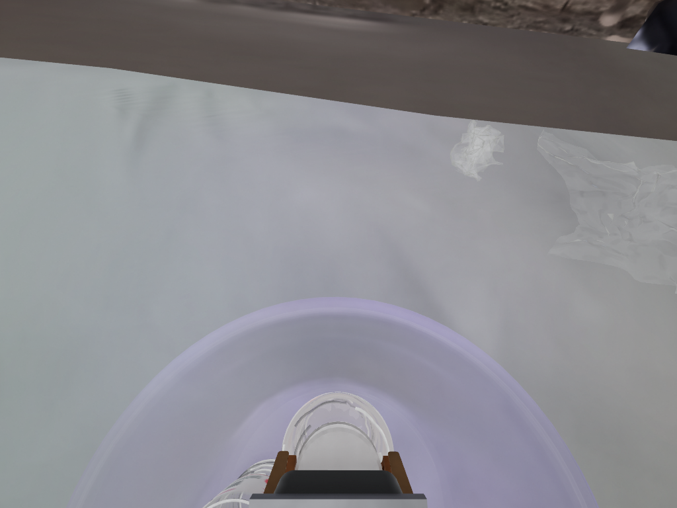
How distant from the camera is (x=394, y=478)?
0.063 m

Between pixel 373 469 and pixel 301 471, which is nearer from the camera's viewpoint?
pixel 301 471

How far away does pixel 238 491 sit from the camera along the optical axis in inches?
7.51

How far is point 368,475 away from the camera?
0.207ft

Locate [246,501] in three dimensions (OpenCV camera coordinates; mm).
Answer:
(-51, 137, 181)

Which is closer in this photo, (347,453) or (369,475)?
(369,475)

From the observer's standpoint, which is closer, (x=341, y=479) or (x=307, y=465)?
(x=341, y=479)

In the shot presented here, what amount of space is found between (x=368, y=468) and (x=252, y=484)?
0.410 ft

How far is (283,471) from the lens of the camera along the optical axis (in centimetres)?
11.9

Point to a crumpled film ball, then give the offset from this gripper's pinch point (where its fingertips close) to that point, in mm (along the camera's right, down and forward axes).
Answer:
(475, 158), offset (167, -201, 270)

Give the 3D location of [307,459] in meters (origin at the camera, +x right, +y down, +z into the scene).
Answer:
(-0.011, 0.077, 0.122)

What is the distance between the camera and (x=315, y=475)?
0.208 feet

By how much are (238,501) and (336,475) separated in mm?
160

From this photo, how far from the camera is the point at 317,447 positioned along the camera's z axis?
12.4 cm

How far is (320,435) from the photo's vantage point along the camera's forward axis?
126 millimetres

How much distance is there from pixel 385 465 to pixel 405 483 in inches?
0.42

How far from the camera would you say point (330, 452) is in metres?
0.123
